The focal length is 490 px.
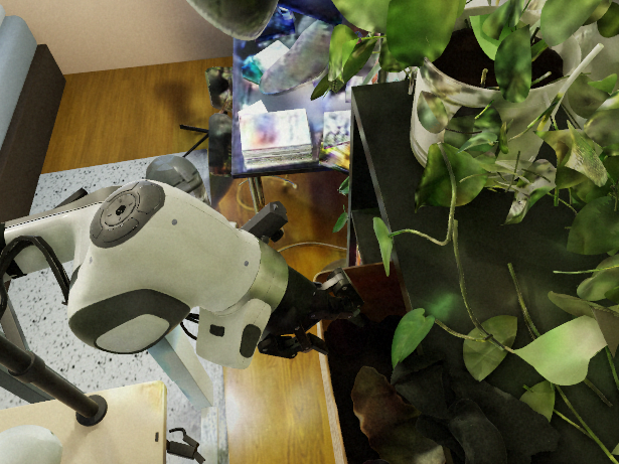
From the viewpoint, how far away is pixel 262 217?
57.0 cm

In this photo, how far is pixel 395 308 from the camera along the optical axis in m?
0.954

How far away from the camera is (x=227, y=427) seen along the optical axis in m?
2.045

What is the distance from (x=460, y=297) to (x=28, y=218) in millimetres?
557

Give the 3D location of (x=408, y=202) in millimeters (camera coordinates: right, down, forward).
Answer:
(165, -49, 815)

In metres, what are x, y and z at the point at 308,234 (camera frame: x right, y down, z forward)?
(-0.003, 0.009, 2.568)

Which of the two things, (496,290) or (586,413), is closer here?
(586,413)

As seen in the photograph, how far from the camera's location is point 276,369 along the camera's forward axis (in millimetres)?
2169

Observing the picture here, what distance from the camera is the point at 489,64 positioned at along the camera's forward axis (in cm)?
72.2

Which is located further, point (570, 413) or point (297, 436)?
point (297, 436)

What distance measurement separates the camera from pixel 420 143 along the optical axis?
81.6 centimetres

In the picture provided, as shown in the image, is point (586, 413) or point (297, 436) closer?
point (586, 413)

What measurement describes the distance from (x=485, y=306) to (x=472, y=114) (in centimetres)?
27.4

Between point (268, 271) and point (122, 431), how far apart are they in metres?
0.840

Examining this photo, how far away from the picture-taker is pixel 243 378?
7.068ft

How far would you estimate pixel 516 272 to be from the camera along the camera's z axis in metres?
0.731

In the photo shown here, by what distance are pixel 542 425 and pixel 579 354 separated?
0.096 meters
